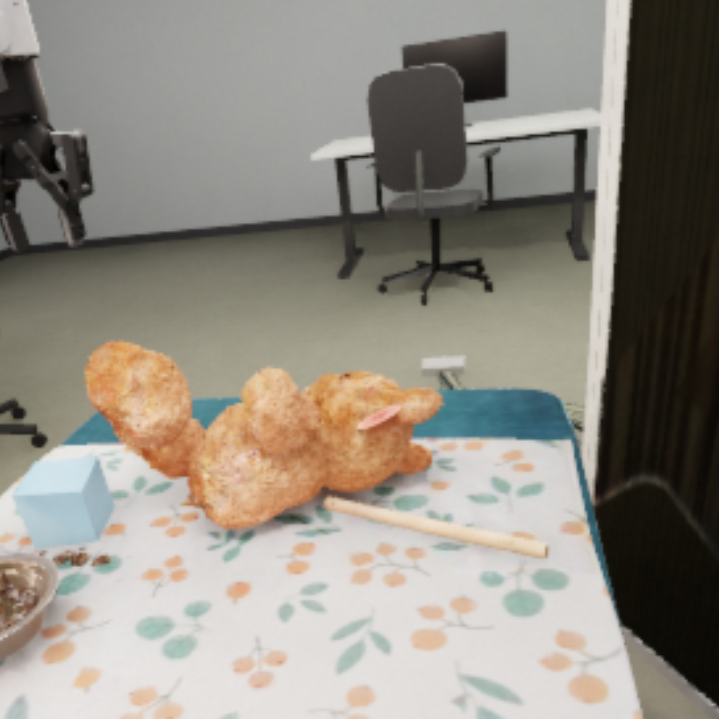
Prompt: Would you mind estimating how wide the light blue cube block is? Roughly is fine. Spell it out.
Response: Four inches.

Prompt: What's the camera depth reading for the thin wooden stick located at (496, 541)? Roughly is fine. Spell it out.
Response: Twenty-six inches.

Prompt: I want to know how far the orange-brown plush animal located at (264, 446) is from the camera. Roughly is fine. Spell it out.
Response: Twenty-seven inches.

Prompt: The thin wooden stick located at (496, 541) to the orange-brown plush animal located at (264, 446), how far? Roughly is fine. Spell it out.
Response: Nine inches.

